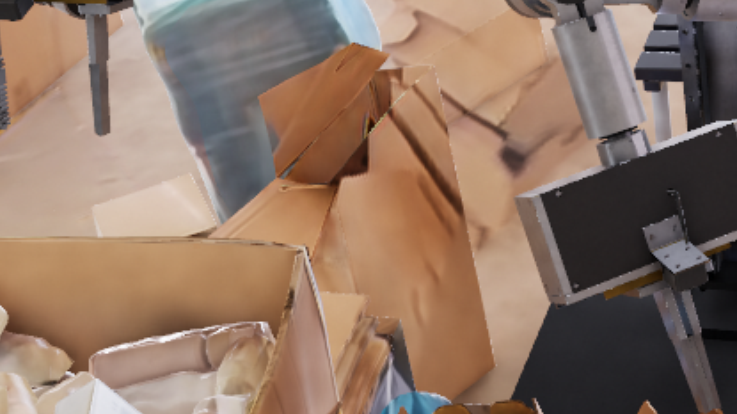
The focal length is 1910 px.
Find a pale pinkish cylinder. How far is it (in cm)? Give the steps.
Position in the image: (130, 374)
Endpoints: (177, 332), (185, 374)
Apparent size = sqrt((185 - 177)^2 + (374 - 332)^2) = 43 px
Real size: about 3.6 cm
Distance = focal length * real size / apparent size = 1910 * 3.6 / 43 = 159.9 cm
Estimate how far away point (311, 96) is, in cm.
244.8
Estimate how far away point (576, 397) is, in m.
2.072
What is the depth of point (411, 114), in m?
2.408
